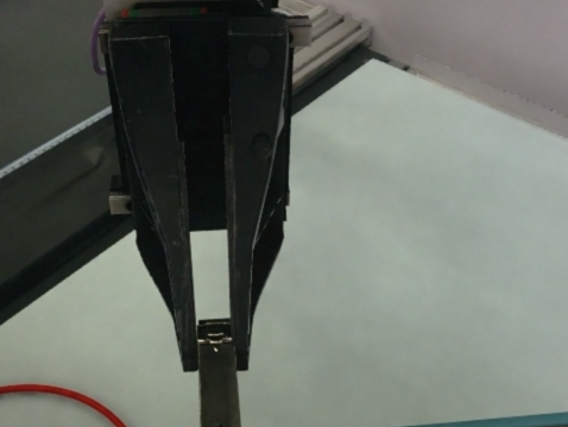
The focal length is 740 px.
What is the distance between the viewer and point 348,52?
1.008 meters

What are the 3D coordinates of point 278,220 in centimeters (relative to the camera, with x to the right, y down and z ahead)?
(-0.2, 0.3, 32.3)

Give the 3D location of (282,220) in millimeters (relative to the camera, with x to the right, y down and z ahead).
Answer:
(-1, 3, 324)

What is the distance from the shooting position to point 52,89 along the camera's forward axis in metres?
0.878

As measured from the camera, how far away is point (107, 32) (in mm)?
273

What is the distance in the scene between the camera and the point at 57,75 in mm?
902

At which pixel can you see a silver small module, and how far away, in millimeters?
[219, 387], 249 millimeters

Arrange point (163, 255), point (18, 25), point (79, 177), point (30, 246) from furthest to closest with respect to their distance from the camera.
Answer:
point (18, 25) → point (79, 177) → point (30, 246) → point (163, 255)

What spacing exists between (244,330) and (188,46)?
106 millimetres

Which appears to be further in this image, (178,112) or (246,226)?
(178,112)

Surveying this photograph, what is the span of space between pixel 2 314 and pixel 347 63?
21.96 inches

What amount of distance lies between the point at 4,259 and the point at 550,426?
0.565m

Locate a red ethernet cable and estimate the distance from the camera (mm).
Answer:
(74, 396), 563 mm

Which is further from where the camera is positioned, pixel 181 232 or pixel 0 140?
pixel 0 140

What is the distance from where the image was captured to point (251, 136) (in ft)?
0.892

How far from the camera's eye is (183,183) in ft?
0.887

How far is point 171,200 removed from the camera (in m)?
0.268

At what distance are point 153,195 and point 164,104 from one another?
0.109 ft

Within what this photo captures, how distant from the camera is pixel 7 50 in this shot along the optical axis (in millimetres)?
939
